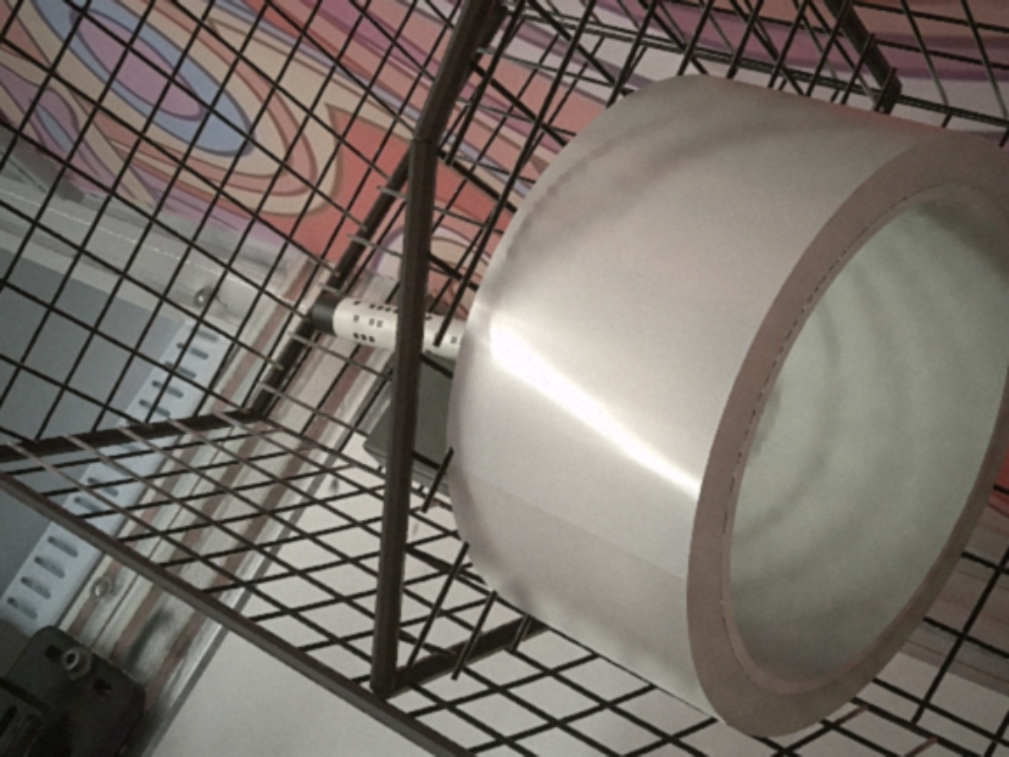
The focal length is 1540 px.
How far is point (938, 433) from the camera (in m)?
0.261
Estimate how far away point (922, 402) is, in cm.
26.3
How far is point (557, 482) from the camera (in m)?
0.211
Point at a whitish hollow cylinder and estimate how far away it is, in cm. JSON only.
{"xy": [747, 533], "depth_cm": 27.2}
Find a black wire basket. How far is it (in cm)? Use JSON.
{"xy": [395, 498], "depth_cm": 22.5}
